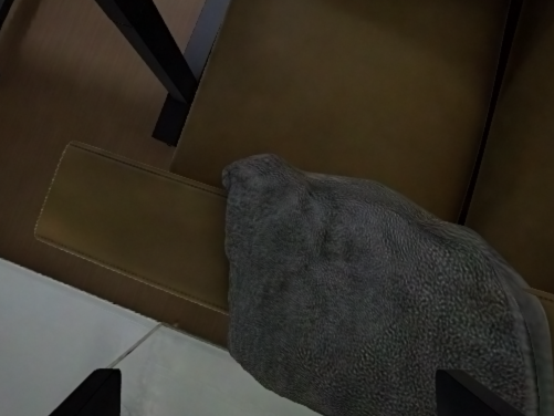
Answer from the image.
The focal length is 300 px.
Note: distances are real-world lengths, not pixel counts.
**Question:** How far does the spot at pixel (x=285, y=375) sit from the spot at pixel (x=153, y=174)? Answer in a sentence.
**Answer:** It comes to 7.9 inches.

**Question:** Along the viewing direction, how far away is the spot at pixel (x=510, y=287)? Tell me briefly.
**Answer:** Looks like 10.2 inches.

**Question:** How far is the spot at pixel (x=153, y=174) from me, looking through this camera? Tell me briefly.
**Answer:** About 10.5 inches.

